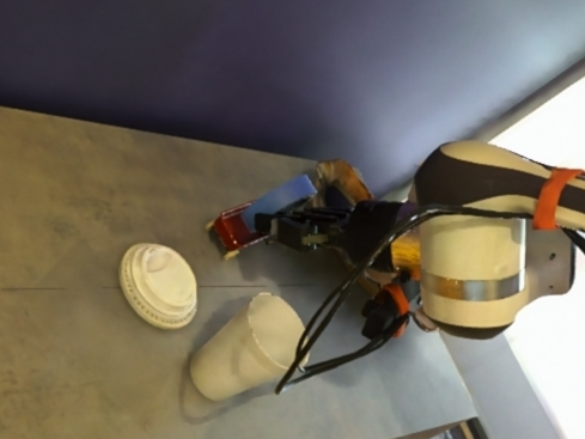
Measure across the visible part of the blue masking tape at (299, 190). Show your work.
True size ≈ 9.2 cm
Edge pixels: (243, 221), (312, 185)
Size in pixels = √((312 − 243)² + (221 − 185)²) = 78 px
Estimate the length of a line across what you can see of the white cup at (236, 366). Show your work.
True size ≈ 12.9 cm
Edge pixels: (205, 397), (293, 311)
Size in pixels = √((293 − 205)² + (397 − 311)²) = 123 px
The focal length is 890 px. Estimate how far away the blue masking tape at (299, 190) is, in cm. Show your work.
Depth = focal length × true size / size in pixels = 890 × 9.2 / 78 = 105.0 cm
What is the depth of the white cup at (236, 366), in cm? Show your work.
Depth = focal length × true size / size in pixels = 890 × 12.9 / 123 = 93.3 cm
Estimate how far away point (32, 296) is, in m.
0.853
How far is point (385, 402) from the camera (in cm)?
118.0
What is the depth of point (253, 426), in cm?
97.2
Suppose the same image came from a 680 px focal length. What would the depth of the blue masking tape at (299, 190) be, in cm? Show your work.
Depth = focal length × true size / size in pixels = 680 × 9.2 / 78 = 80.2 cm
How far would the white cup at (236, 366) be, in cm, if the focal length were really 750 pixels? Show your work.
Depth = focal length × true size / size in pixels = 750 × 12.9 / 123 = 78.7 cm
